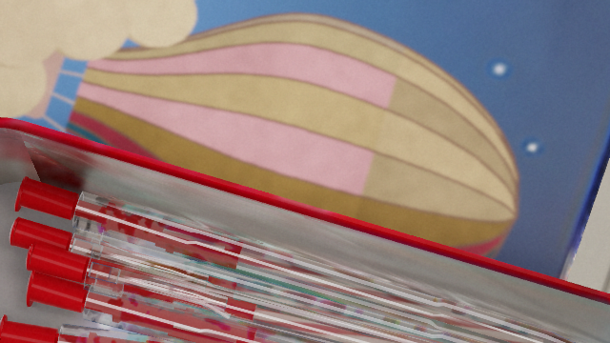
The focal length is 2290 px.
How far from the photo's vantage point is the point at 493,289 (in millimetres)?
535

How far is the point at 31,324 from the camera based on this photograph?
567 millimetres

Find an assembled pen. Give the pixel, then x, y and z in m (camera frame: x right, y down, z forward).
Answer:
[116,314], at (-0.046, 0.035, 0.557)

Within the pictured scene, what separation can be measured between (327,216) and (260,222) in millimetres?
28

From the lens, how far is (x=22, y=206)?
1.872 ft

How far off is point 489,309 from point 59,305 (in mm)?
105

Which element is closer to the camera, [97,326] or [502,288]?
[502,288]

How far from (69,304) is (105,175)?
1.50 inches

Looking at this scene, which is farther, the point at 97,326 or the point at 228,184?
the point at 97,326

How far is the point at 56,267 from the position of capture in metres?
0.559

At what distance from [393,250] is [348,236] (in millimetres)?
11

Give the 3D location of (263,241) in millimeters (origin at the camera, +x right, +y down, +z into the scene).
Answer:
(-10, 17, 562)

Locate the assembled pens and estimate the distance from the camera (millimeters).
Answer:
[62,201], 567 millimeters

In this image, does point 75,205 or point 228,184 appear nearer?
point 228,184

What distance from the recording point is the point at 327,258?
0.559 metres

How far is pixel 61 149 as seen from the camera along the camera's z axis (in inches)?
20.72

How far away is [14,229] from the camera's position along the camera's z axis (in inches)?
22.16

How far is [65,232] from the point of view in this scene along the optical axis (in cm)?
56.6

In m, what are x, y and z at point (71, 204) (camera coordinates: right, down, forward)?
(-0.058, 0.008, 0.567)
